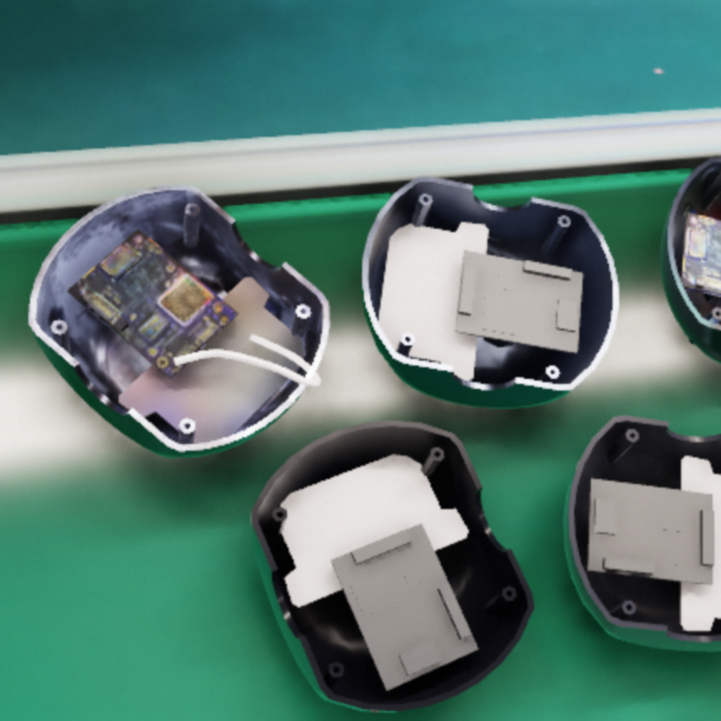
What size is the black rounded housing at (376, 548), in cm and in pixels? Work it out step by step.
Physical size ≈ 11.2 cm
Edge pixels: (324, 435), (447, 699)
Size in pixels = √((447 - 324)² + (699 - 435)²) = 291 px
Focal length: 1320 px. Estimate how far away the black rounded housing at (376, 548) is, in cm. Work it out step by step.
Depth = focal length × physical size / size in pixels = 1320 × 11.2 / 291 = 50.8 cm
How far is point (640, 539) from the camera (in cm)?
54.7
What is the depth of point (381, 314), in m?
0.563
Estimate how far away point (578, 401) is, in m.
0.599
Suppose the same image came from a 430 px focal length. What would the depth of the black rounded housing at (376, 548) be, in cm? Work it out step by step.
Depth = focal length × physical size / size in pixels = 430 × 11.2 / 291 = 16.5 cm
